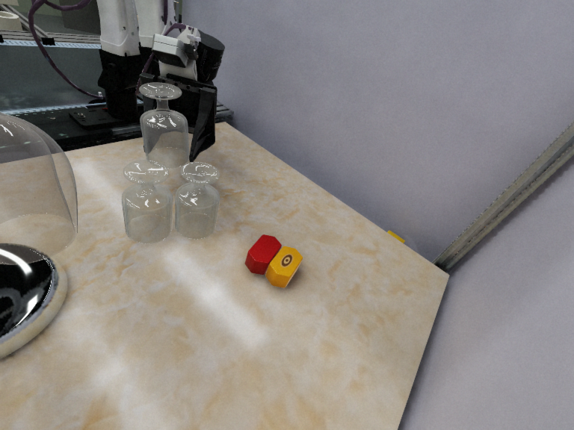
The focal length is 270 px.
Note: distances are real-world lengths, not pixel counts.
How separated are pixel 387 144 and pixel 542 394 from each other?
51.3 cm

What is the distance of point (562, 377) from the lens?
0.646 ft

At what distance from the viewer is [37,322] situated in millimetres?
295

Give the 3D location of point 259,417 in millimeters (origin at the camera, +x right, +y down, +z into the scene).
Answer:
(-30, 223, 300)

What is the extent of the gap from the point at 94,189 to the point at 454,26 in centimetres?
69.0

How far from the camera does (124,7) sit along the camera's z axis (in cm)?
49.8

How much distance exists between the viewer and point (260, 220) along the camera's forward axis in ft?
1.750

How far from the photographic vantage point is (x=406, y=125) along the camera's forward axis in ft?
1.913

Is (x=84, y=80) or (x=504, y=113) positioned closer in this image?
(x=504, y=113)

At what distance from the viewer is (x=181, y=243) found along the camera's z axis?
1.447ft

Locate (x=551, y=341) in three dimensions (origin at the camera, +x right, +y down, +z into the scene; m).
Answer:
(0.221, 0.106, 0.229)

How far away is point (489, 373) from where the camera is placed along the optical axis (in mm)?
273

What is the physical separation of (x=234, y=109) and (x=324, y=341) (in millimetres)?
732

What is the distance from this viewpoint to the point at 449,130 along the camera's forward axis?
0.541 m

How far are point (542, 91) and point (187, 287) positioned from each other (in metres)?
0.638

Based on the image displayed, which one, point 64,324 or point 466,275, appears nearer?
point 64,324

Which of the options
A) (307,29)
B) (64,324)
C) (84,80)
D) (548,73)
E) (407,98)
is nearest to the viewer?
(64,324)
